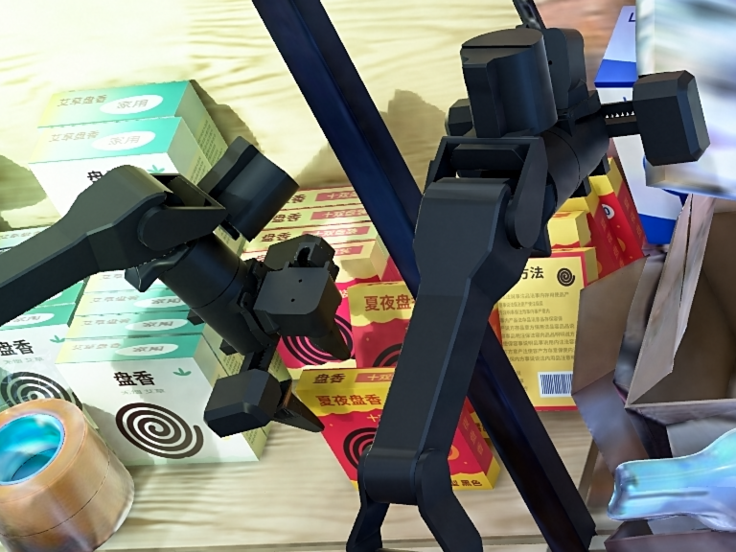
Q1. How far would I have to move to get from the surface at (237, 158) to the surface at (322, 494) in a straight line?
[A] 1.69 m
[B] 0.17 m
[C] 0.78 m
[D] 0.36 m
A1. [D]

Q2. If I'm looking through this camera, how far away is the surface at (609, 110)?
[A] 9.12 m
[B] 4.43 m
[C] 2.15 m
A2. [C]

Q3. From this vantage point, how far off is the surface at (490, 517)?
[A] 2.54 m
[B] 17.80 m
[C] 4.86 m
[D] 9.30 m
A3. [A]

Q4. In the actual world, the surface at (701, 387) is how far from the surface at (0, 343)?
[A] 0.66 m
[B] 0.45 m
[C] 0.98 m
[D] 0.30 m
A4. [A]

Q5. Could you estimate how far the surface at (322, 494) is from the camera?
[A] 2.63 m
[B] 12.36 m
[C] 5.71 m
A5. [A]

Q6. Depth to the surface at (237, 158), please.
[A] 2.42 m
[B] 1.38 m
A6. [A]

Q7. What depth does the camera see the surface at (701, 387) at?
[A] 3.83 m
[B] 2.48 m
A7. [B]

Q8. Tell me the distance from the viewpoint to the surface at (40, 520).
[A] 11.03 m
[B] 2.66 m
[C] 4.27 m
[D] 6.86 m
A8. [B]

